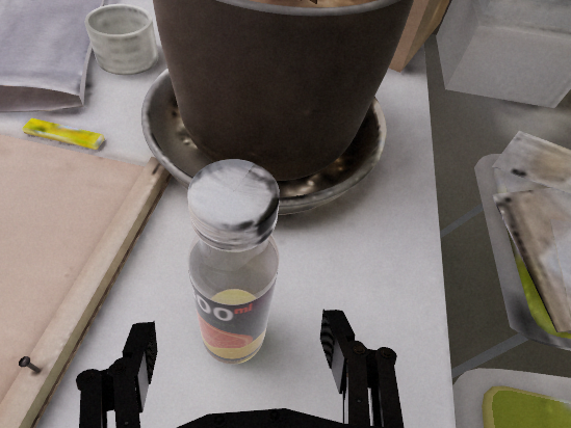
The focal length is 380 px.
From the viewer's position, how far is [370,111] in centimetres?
46.9

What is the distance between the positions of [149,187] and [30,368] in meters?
0.18

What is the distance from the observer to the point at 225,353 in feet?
0.92

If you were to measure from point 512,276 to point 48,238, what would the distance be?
2.495 ft

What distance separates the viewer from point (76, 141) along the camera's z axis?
42.3 cm

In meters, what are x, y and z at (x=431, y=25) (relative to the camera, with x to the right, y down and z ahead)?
(0.233, -0.304, 0.622)

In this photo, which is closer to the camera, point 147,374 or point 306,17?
point 147,374

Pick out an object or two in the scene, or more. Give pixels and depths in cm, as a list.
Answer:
- small cup [129,45]: 48.3 cm
- small yellow block [34,130]: 42.4 cm

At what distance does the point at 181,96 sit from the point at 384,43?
0.18 metres

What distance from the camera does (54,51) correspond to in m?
0.49

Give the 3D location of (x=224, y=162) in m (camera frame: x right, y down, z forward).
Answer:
(-0.029, -0.024, 0.179)

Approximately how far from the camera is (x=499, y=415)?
0.57 metres

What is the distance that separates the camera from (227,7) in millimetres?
253

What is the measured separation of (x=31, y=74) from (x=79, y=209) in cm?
19.7

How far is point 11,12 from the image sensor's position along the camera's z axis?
0.54 m

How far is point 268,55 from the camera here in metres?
0.27

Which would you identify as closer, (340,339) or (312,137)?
(340,339)

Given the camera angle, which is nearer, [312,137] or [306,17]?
[306,17]
